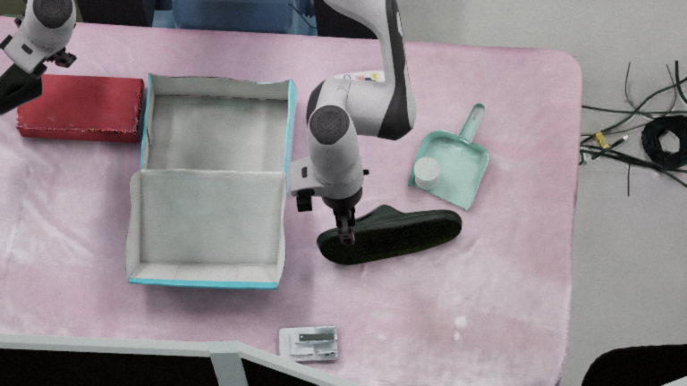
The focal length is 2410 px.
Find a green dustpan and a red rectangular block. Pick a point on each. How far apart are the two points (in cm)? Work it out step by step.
Green dustpan: at (454, 154), depth ≈ 462.6 cm
Red rectangular block: at (104, 103), depth ≈ 464.6 cm
Difference in the image plane ≈ 68.2 cm
Depth difference = 464.6 - 462.6 = 2.0 cm
Total distance = sqrt(difference in the image plane^2 + depth difference^2) = sqrt(68.2^2 + 2.0^2) = 68.2 cm
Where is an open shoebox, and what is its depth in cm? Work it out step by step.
Pixel: (196, 222)
Edge pixels: (203, 287), (217, 76)
Size in pixels = sqrt((217 - 203)^2 + (287 - 76)^2) = 211 px
True size ≈ 42.3 cm
Distance = focal length * true size / size in pixels = 2410 * 42.3 / 211 = 483.1 cm
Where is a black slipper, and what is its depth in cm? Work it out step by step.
Pixel: (372, 240)
Edge pixels: (317, 245), (459, 216)
Size in pixels = sqrt((459 - 317)^2 + (245 - 216)^2) = 145 px
True size ≈ 27.4 cm
Distance = focal length * true size / size in pixels = 2410 * 27.4 / 145 = 455.4 cm
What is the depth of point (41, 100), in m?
4.653
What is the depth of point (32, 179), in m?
4.648
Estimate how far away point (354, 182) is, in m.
4.196
